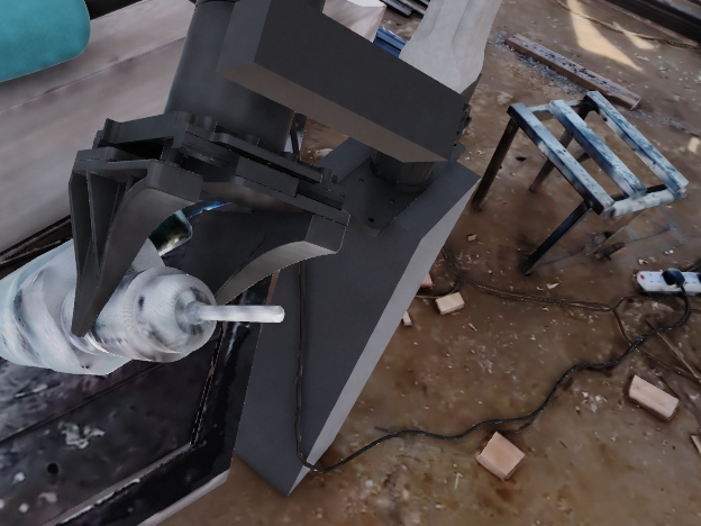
Which of these is closer to the viewer: point x=157, y=108 or the dark power cord located at x=299, y=401?

point x=157, y=108

Camera-to-small wood offcut located at x=507, y=452 range (cm)?

138.3 cm

quick check: point x=25, y=133 or the white power strip located at x=652, y=281 closer to cam?

point x=25, y=133

